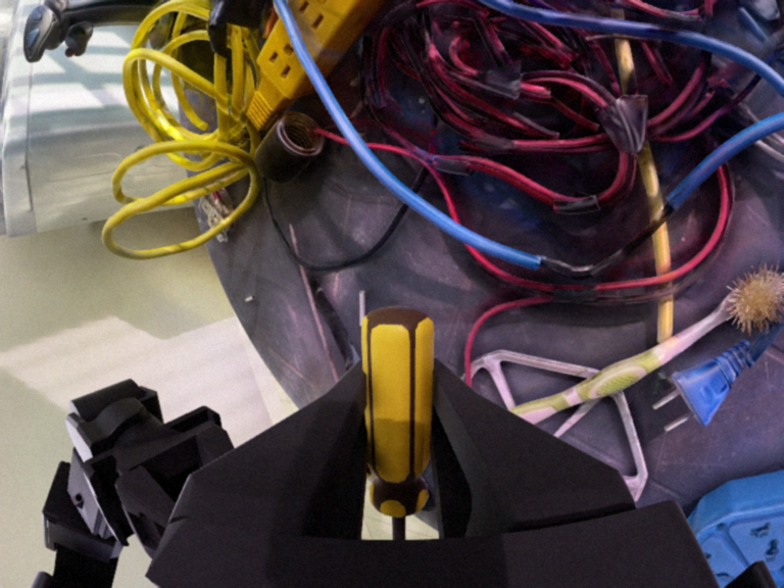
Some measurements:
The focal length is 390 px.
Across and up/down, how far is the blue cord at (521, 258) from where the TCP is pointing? right 0.056 m, then up 0.015 m
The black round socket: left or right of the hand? left
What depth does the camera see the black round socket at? 0.253 m
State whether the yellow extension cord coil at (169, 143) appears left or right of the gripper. left
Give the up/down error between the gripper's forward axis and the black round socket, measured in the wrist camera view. up 0.044 m
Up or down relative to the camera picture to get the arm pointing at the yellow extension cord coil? up
